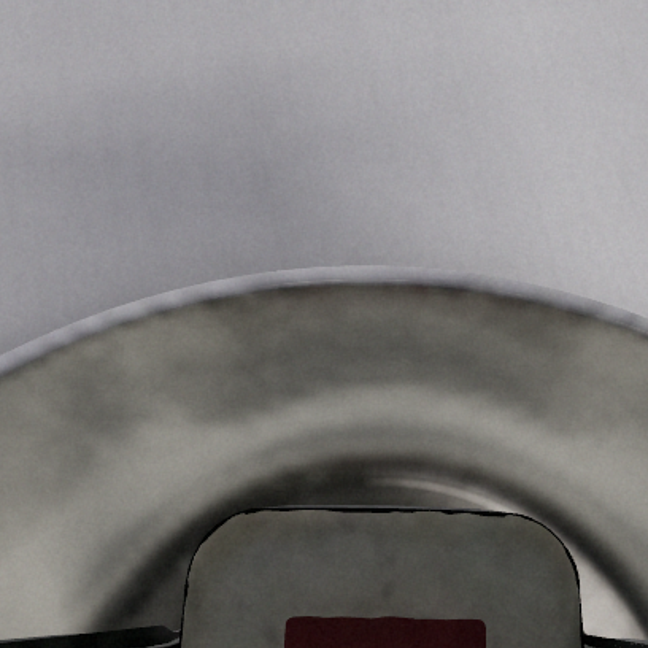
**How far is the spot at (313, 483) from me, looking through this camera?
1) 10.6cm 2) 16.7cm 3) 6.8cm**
1

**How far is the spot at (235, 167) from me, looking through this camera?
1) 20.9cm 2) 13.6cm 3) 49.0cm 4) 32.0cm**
2

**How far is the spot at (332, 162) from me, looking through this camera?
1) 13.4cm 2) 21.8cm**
1

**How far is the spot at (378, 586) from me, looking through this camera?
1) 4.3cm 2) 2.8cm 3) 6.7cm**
3

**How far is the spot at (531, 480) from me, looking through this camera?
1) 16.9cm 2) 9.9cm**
2

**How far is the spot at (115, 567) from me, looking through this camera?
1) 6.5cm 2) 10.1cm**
2

